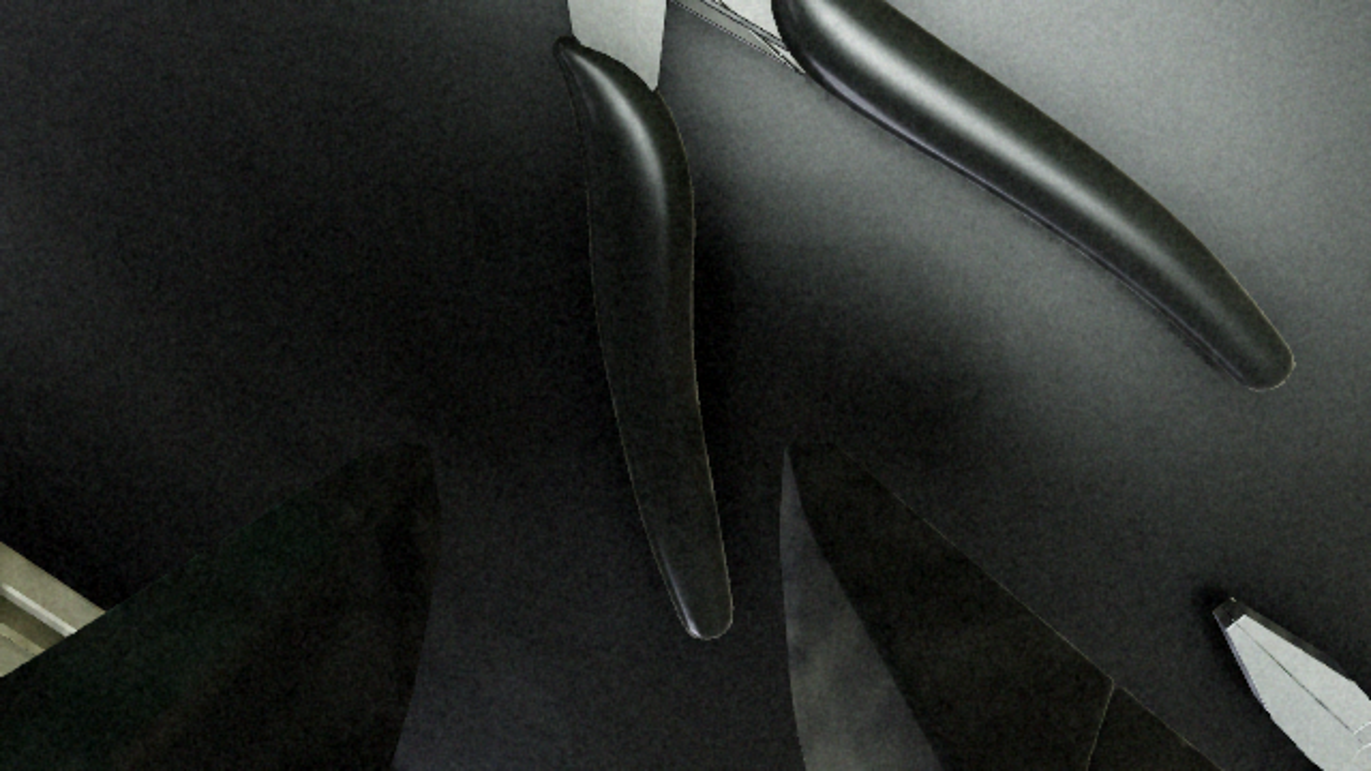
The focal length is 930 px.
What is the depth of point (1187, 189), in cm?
12.5
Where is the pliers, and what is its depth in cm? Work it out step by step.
Pixel: (1344, 722)
Edges: (1268, 714), (1326, 655)
Apparent size = √((1326 − 1268)² + (714 − 655)²) = 83 px
True size ≈ 1.3 cm
Depth = focal length × true size ÷ apparent size = 930 × 1.3 ÷ 83 = 14.6 cm
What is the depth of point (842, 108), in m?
0.12
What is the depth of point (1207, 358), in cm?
13.4
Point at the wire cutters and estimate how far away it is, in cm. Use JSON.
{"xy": [1050, 170], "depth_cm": 11.5}
